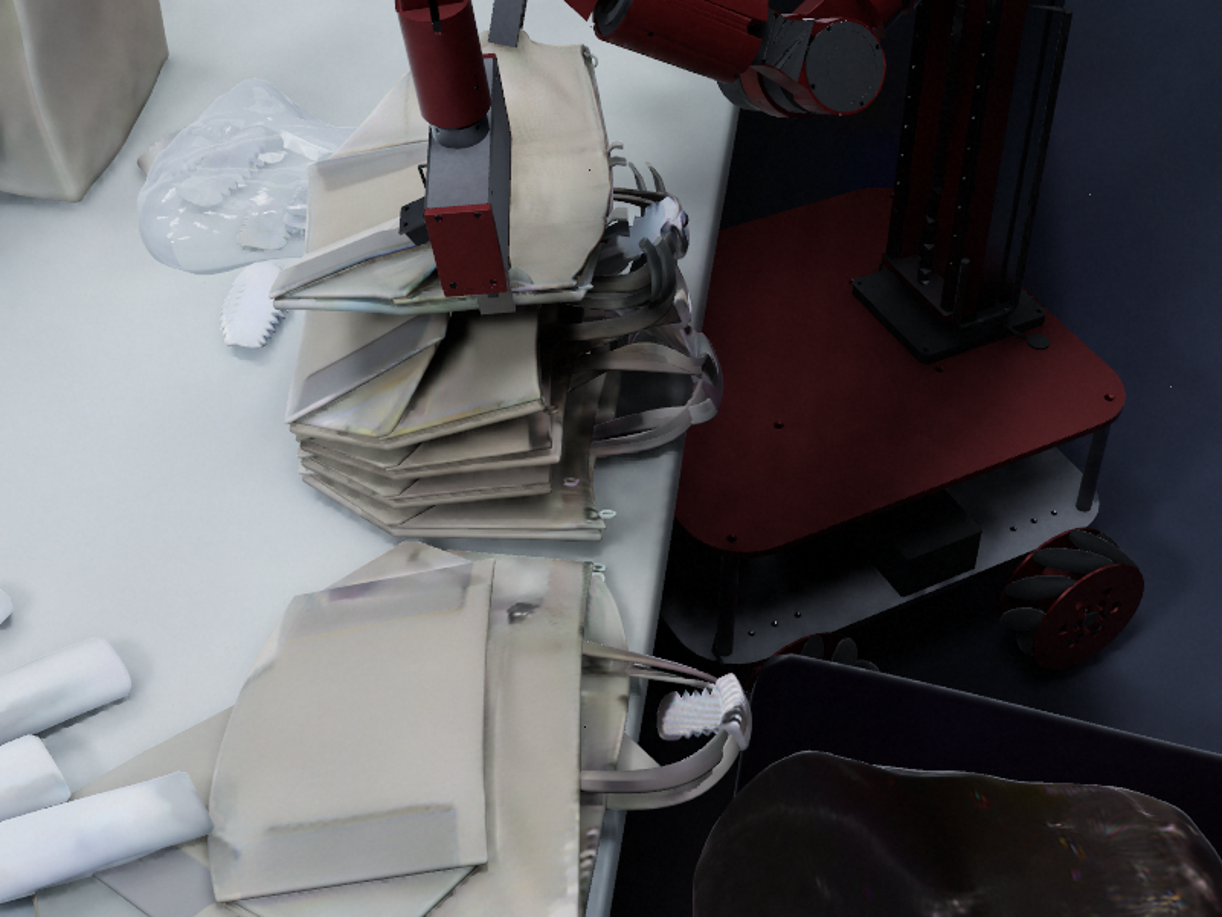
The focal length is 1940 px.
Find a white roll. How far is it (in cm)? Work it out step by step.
Position in the image: (67, 838)
Opposite edges: (87, 798), (108, 864)
Apparent size = √((108 - 87)² + (864 - 798)²) = 69 px
True size ≈ 4.5 cm
Depth = focal length · true size / apparent size = 1940 · 4.5 / 69 = 126.5 cm
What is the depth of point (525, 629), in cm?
141.3
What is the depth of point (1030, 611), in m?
2.347
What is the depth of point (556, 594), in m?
1.450
